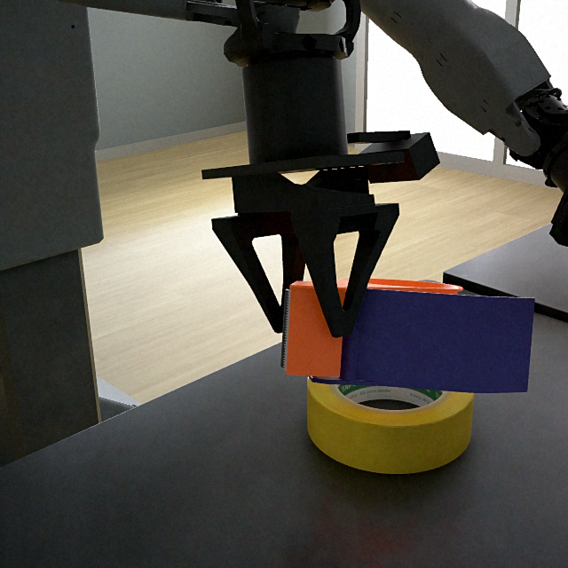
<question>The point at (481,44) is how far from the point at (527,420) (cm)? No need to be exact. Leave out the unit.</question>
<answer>49</answer>
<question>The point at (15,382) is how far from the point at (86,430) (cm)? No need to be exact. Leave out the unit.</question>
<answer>41</answer>
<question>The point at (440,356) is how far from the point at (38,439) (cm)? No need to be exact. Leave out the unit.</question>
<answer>69</answer>
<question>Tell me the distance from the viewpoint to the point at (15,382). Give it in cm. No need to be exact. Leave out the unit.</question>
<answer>96</answer>
